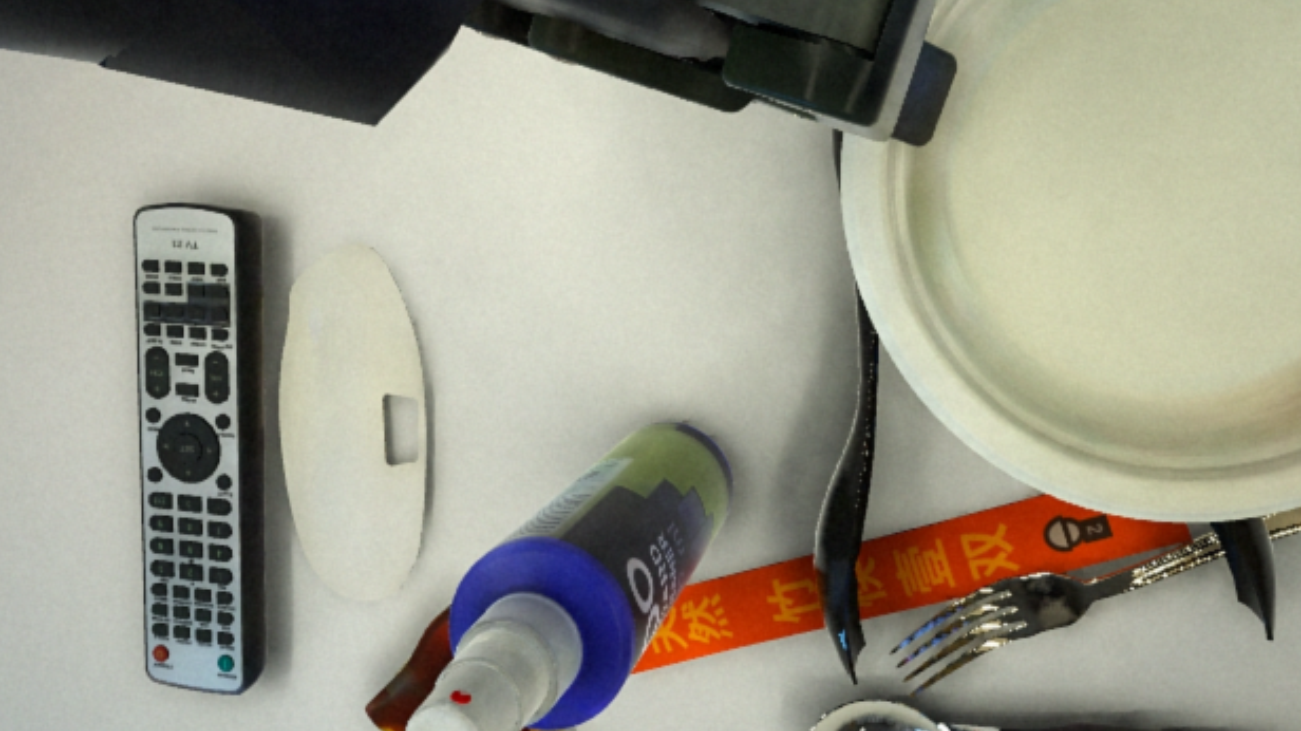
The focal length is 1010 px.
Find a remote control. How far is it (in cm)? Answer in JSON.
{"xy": [197, 514], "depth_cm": 41.6}
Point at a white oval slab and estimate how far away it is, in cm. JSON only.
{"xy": [328, 497], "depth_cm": 42.4}
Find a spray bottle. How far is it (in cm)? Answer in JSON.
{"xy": [564, 590], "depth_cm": 25.4}
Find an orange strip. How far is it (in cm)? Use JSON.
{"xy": [1076, 533], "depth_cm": 36.0}
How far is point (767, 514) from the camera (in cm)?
38.8
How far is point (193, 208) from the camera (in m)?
0.404
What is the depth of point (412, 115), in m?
0.406
